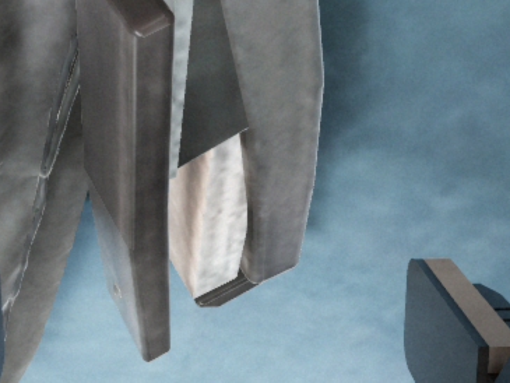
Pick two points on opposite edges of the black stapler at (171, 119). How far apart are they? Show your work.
Actual size ≈ 5.3 cm
Edges: (82, 124), (321, 112)
Size in pixels = √((321 − 82)² + (124 − 112)²) = 239 px
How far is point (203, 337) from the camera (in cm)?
28.1
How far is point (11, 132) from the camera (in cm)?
18.0
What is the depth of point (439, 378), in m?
0.129
